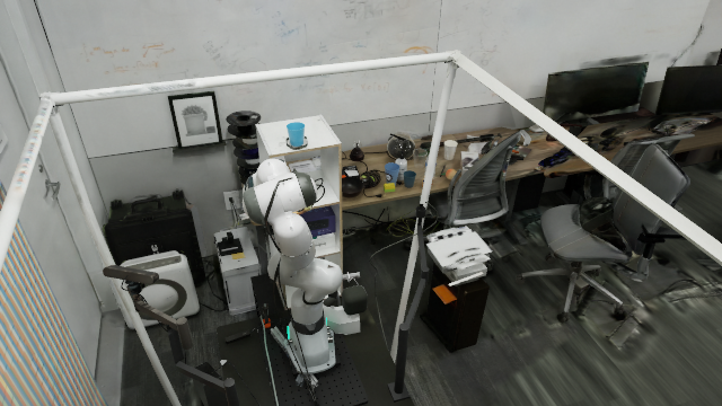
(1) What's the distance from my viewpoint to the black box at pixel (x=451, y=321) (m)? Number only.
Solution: 2.98
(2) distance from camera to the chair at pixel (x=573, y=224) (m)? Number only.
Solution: 3.25
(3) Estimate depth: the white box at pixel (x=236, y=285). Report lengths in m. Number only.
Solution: 3.14
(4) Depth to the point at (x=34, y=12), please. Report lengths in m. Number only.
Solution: 2.49
